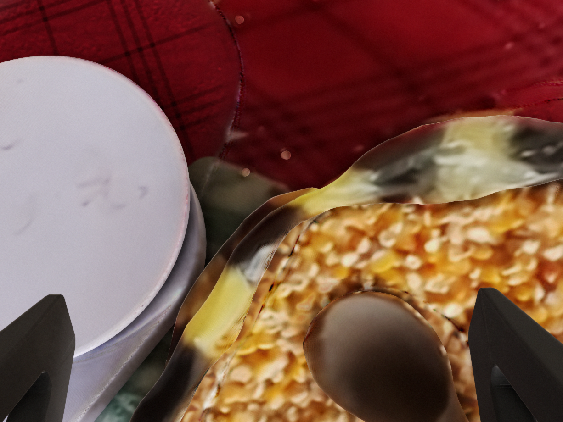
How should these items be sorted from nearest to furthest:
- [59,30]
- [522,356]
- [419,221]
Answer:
[522,356]
[419,221]
[59,30]

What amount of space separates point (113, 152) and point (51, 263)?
0.184ft

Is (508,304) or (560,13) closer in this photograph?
(508,304)

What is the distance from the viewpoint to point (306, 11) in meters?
0.351

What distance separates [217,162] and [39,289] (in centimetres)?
10.5

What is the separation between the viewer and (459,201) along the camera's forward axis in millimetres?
268

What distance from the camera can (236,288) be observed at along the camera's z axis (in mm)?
267

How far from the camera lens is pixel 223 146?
0.335m

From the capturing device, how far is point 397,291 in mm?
275

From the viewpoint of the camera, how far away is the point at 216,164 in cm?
33.3

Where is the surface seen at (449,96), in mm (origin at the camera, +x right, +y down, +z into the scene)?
(85, -58, 332)

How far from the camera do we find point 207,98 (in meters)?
0.342

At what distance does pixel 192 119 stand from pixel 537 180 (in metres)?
0.172

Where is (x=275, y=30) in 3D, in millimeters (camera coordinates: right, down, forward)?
(-3, -96, 349)

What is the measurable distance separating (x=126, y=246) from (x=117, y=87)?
76mm

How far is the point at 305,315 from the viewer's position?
0.279 metres

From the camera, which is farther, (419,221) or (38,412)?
(419,221)

